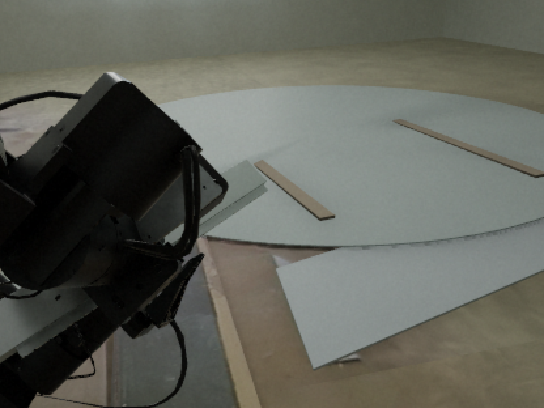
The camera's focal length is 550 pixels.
Need depth of pixel x=288, y=249 from the camera.
Answer:
1196 millimeters from the camera.
camera to pixel x=433, y=152 distance pls
Answer:
Depth: 1726 millimeters.
Depth of pixel x=38, y=166 from the viewer?
Answer:
287 millimeters.
Camera-to-pixel x=259, y=149 range?
Answer:
I'd say 1753 millimeters.
Which is the more distant of pixel x=324, y=264 and pixel x=386, y=399?
Answer:
I think pixel x=324, y=264.
How much is the distance from pixel x=288, y=249 to pixel x=433, y=152?
Answer:
I get 744 millimeters.
i need the depth for pixel x=460, y=400
Answer:
It's about 788 millimeters away.
